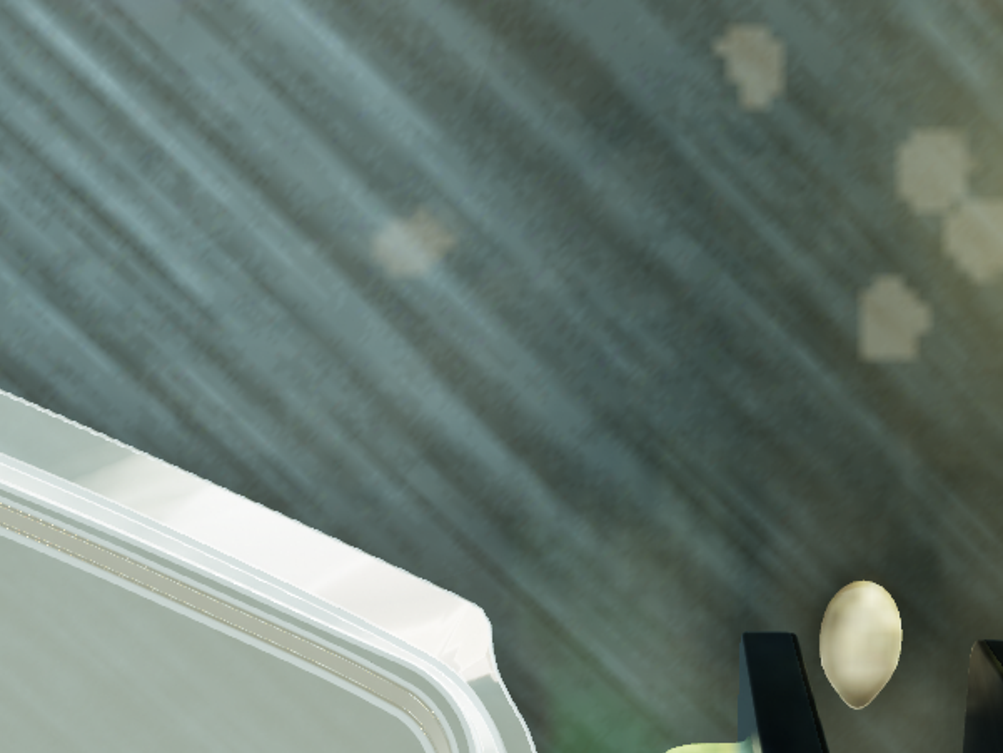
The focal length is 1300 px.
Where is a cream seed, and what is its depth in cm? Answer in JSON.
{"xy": [865, 643], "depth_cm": 18.0}
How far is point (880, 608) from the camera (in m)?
0.18
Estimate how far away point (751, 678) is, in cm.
14.8
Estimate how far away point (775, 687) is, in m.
0.15
